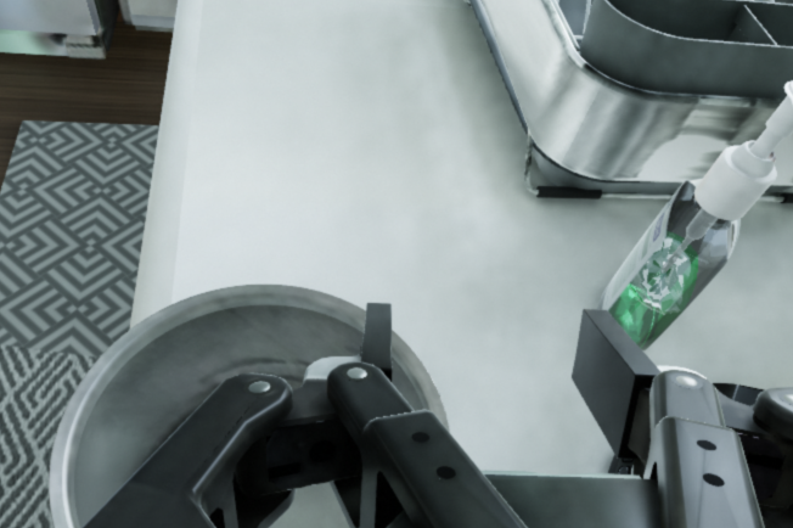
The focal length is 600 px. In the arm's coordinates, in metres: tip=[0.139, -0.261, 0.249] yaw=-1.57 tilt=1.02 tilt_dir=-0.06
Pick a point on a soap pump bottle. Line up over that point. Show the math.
Soap pump bottle: at (646, 290)
Spot straight below the gripper: (397, 509)
Error right in the picture: about 0.136 m
Error up in the picture: about 0.119 m
Picture right, in the arm's axes = (cos(yaw), sin(yaw)) = (cos(-1.57), sin(-1.57)) = (0.001, -1.000)
Picture up, in the arm's axes = (-sin(yaw), cos(yaw)) = (1.000, 0.001)
Move = error right * picture right + error up * picture up = 0.136 * (0.001, -1.000) + 0.119 * (1.000, 0.001) = (0.119, -0.136) m
Target = tip + move = (0.139, -0.261) + (0.119, -0.136) = (0.258, -0.397) m
Distance to move = sqrt(0.119^2 + (-0.136)^2) = 0.181 m
Lined up already (within 0.02 m)? 0.181 >= 0.02, so no
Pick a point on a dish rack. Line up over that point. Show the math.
Dish rack: at (652, 112)
Spot straight below the gripper: (397, 509)
Error right in the picture: about 0.140 m
Error up in the picture: about 0.219 m
Picture right, in the arm's axes = (cos(yaw), sin(yaw)) = (cos(-1.57), sin(-1.57)) = (0.001, -1.000)
Picture up, in the arm's axes = (-sin(yaw), cos(yaw)) = (1.000, 0.001)
Move = error right * picture right + error up * picture up = 0.140 * (0.001, -1.000) + 0.219 * (1.000, 0.001) = (0.219, -0.140) m
Target = tip + move = (0.139, -0.261) + (0.219, -0.140) = (0.358, -0.401) m
Distance to move = sqrt(0.219^2 + (-0.140)^2) = 0.260 m
Lined up already (within 0.02 m)? 0.260 >= 0.02, so no
